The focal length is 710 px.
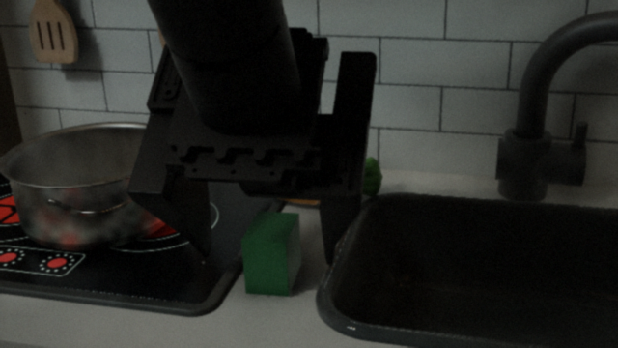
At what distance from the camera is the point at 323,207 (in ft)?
1.184

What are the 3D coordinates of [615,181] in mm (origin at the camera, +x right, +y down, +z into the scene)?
(236, 6, 546)

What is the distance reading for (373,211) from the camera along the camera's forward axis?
51.9cm

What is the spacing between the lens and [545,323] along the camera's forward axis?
0.484m

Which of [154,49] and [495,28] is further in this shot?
[154,49]

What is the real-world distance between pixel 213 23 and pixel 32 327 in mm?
221

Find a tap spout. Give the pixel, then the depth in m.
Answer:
(564,39), 0.472 m

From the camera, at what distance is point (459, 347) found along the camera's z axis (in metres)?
0.367

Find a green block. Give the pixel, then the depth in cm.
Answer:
(266, 231), 42.1 cm

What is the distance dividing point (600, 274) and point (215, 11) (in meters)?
0.355

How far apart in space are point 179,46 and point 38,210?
0.210 metres

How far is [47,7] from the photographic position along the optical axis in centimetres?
58.6

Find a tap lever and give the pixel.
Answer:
(573, 178)

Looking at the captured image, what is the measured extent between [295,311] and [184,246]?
0.106 m

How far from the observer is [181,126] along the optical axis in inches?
14.34

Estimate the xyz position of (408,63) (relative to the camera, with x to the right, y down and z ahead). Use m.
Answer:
(0.078, -0.086, 0.550)

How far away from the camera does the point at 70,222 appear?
1.503 ft

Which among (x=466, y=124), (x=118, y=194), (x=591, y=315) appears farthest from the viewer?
(x=466, y=124)

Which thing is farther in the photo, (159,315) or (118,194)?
(118,194)

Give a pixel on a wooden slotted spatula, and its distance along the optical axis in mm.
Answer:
(46, 39), 598 mm

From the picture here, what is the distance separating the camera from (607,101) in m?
0.524
